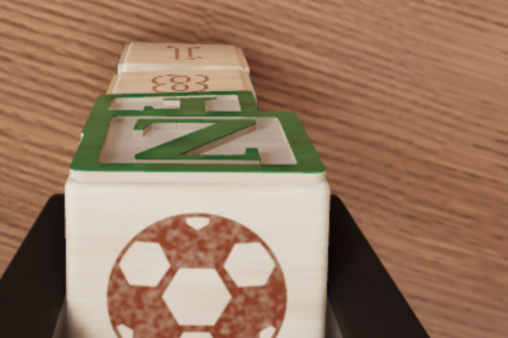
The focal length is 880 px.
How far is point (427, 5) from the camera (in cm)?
22.3
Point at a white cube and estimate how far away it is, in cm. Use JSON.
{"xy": [191, 250], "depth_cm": 9.8}
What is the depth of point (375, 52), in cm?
22.5
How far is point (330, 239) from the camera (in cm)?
10.6
